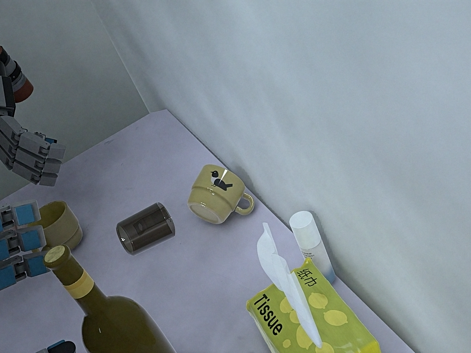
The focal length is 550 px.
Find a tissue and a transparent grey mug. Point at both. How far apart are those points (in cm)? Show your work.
Tissue: at (265, 245), depth: about 64.2 cm
Transparent grey mug: at (160, 224), depth: about 93.3 cm
Gap across the image: about 16.3 cm
Depth gap = 93.3 - 64.2 = 29.1 cm
Distance = sqrt(gap across the image^2 + depth gap^2) = sqrt(16.3^2 + 29.1^2) = 33.4 cm
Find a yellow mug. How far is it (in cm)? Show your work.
Position in the image: (213, 183)
Edges: (193, 183), (236, 205)
Apparent span = sqrt((236 - 193)^2 + (205 - 183)^2) = 48 px
Actual span: about 8.2 cm
Depth = focal length * actual span / apparent span = 550 * 8.2 / 48 = 94.0 cm
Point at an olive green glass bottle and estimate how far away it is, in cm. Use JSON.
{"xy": [107, 335], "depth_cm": 61.6}
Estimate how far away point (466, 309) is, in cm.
47.4
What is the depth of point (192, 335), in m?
0.79
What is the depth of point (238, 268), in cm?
85.9
